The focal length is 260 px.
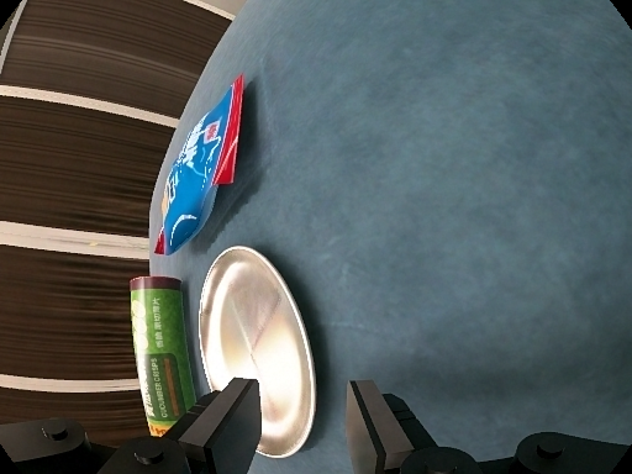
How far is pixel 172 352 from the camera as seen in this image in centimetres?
22.8

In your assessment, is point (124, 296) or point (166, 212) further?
point (124, 296)

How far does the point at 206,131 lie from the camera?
193 mm

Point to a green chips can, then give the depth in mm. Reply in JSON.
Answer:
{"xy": [169, 373], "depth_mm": 216}

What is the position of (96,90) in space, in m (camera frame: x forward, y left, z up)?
(0.585, 0.779, 0.520)

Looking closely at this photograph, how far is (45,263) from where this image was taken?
45.3cm

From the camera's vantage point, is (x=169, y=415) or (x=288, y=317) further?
(x=169, y=415)

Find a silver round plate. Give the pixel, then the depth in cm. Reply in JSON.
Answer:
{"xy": [253, 314], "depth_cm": 15.7}

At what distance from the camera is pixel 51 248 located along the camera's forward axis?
46.2 cm

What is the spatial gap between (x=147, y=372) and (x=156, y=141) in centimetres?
85.7

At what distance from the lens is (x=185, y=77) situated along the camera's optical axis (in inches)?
30.18

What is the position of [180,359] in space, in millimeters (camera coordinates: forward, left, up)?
(234, 147, -133)

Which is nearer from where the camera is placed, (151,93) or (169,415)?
(169,415)

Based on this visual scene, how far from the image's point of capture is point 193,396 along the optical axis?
0.759 ft

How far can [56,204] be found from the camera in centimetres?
49.6

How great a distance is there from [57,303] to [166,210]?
718 mm

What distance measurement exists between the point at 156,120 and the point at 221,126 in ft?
2.825

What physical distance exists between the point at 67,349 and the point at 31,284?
23.0cm

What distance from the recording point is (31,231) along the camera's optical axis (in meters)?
0.421
